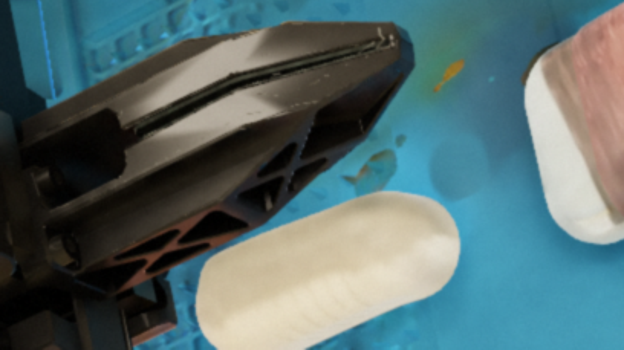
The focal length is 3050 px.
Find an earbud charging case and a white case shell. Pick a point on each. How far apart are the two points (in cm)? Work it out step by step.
Earbud charging case: pixel (614, 95), depth ≈ 60.1 cm
White case shell: pixel (288, 266), depth ≈ 63.5 cm
Difference across the image ≈ 7.4 cm
Depth difference = 63.5 - 60.1 = 3.4 cm
Straight-line distance = √(difference across the image² + depth difference²) = √(7.4² + 3.4²) = 8.1 cm
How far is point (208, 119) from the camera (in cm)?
54.1
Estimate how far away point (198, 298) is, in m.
0.650
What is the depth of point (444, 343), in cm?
63.5
